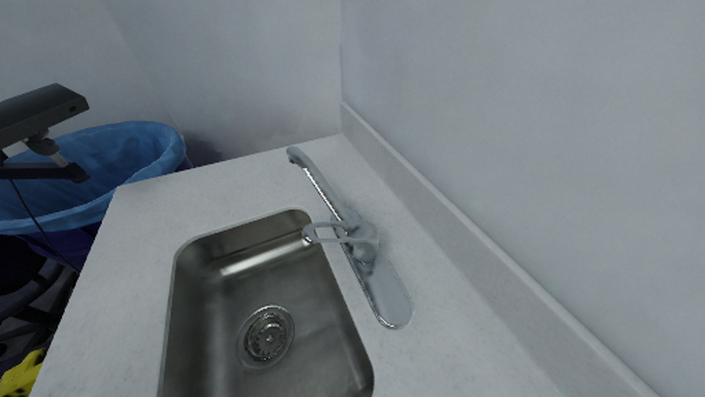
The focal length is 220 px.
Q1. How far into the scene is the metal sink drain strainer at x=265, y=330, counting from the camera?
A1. 49.7 centimetres

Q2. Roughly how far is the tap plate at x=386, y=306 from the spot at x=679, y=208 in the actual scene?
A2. 30.6 centimetres

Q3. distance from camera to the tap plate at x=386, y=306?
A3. 34.7 centimetres

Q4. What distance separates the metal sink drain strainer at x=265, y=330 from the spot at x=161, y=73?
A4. 100.9 centimetres

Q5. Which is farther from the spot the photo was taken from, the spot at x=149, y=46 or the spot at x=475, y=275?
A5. The spot at x=149, y=46

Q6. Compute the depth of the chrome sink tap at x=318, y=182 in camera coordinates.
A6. 39.2 centimetres

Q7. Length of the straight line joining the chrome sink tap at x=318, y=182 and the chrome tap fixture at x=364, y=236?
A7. 12.9 centimetres

